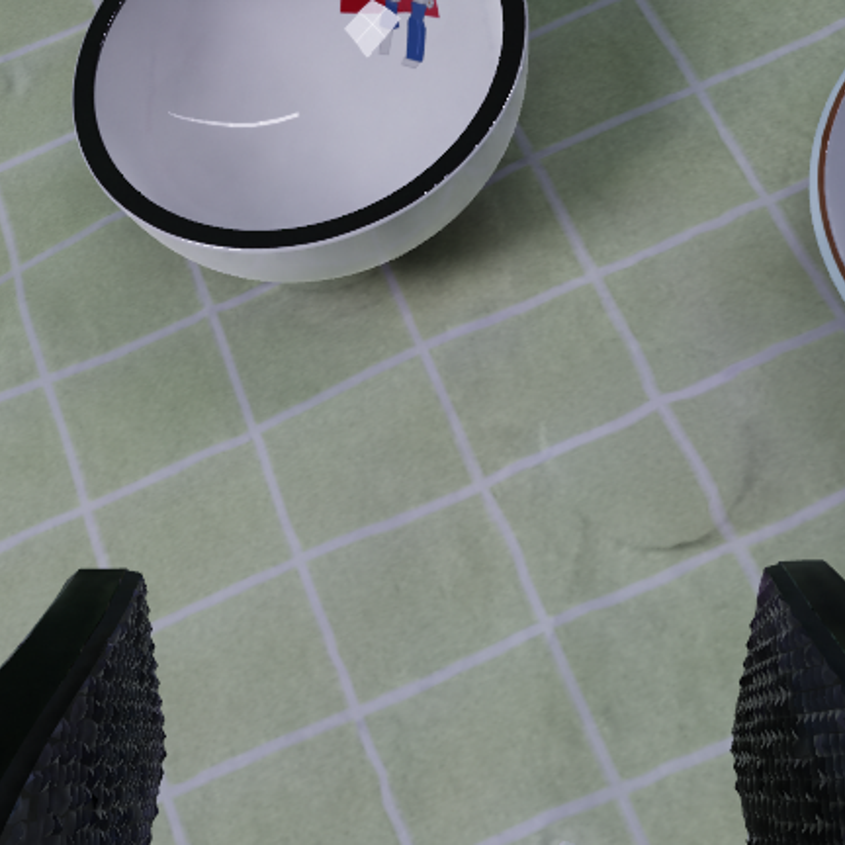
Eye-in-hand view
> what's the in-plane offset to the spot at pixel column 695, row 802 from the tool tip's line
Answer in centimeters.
Shift 5.7cm to the right and 14.0cm down.
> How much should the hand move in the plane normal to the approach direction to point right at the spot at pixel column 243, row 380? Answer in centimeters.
Shift 4.6cm to the left and 9.8cm down.
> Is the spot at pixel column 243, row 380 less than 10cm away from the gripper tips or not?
no
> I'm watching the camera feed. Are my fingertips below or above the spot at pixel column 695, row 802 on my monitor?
The fingertips appear above the spot at pixel column 695, row 802 in the picture.
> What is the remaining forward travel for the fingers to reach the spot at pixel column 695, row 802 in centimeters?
Roughly 11.3cm ahead of the tips.
